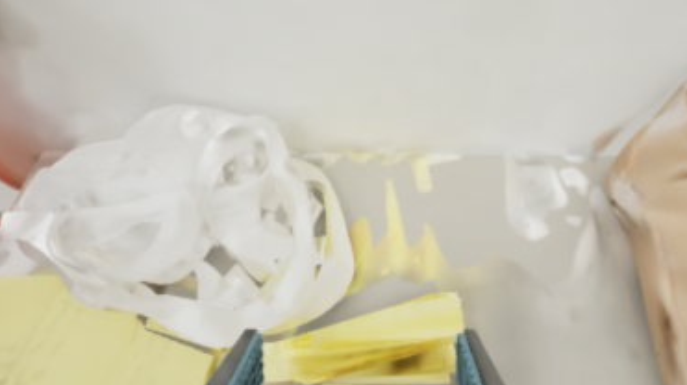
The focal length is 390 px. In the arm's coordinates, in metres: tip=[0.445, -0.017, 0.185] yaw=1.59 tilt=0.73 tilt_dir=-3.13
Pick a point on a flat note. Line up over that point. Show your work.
Flat note: pixel (404, 372)
Spot straight below the gripper: (367, 365)
Gap right in the picture ≈ 0.025 m
Gap up in the picture ≈ -0.004 m
Picture right, in the arm's axes = (cos(yaw), sin(yaw)) = (cos(1.59), sin(1.59)) = (-0.019, 1.000)
Picture up, in the arm's axes = (-sin(yaw), cos(yaw)) = (-1.000, -0.019)
Move = gap right × picture right + gap up × picture up = 0.025 × (-0.019, 1.000) + (-0.004) × (-1.000, -0.019) = (0.004, 0.025) m
Target = tip + move = (0.445, -0.017) + (0.004, 0.025) = (0.449, 0.008) m
Distance to move = √(0.004² + 0.025²) = 0.025 m
Lined up before the move (within 0.02 m)? 0.025 ≥ 0.02, so no
